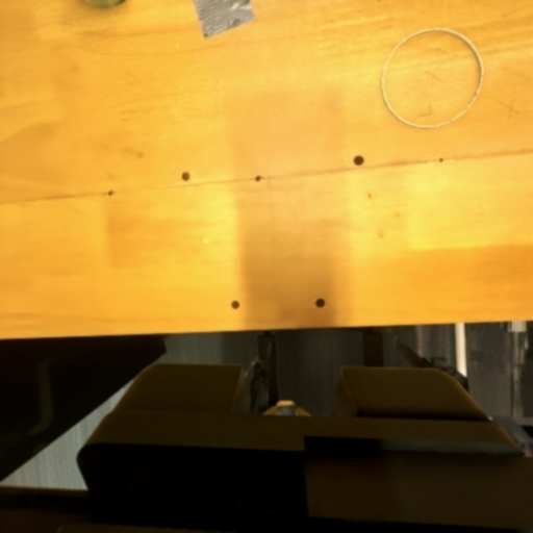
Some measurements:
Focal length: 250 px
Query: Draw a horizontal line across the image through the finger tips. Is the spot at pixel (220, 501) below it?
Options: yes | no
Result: yes
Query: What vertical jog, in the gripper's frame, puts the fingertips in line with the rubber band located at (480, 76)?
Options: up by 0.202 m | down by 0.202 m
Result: up by 0.202 m
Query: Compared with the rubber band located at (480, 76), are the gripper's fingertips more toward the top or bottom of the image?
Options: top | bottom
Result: bottom
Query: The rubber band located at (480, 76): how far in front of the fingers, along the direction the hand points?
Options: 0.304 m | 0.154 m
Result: 0.154 m
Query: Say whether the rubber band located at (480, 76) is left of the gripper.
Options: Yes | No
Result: No
